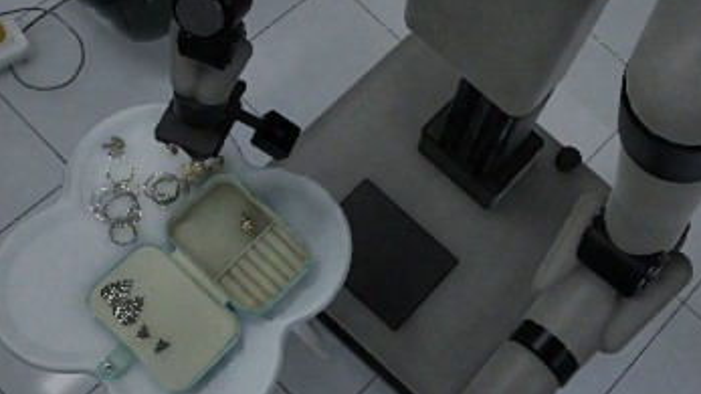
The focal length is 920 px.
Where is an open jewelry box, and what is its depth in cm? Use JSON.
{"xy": [285, 251], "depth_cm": 109.6}
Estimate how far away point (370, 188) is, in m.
1.45
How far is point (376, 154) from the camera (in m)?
1.48
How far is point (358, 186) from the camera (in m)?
1.45
